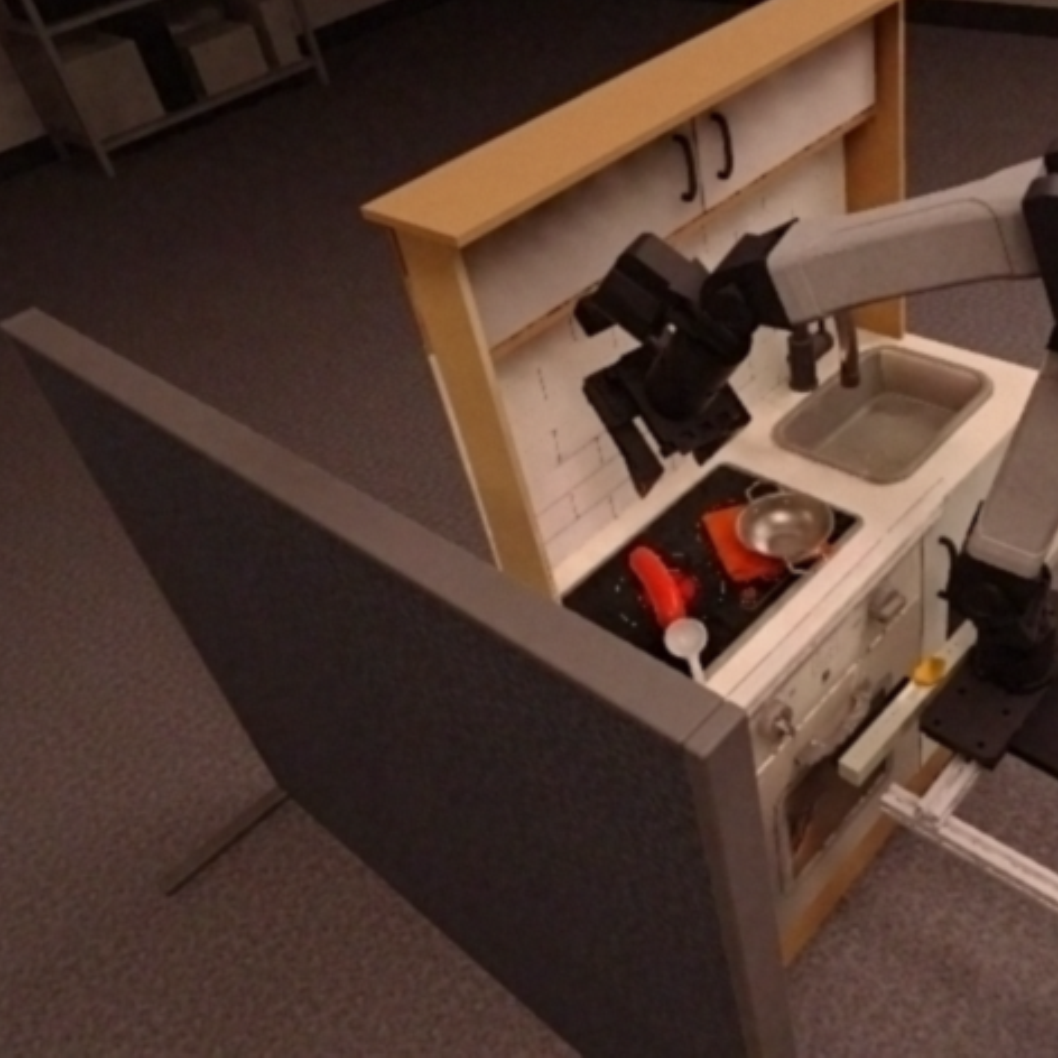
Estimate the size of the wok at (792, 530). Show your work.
True span: about 8.8 cm
Opposite edges: (742, 511), (823, 542)
Span in the image = sqrt((823 - 742)^2 + (542 - 511)^2) = 87 px
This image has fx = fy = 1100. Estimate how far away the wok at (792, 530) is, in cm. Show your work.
Distance from the camera = focal length * true span / span in the image = 1100 * 8.8 / 87 = 111.3 cm
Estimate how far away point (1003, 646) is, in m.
0.88
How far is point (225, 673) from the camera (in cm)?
152.3
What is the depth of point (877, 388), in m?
1.39
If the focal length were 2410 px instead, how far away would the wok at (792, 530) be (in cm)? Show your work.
Distance from the camera = focal length * true span / span in the image = 2410 * 8.8 / 87 = 243.8 cm
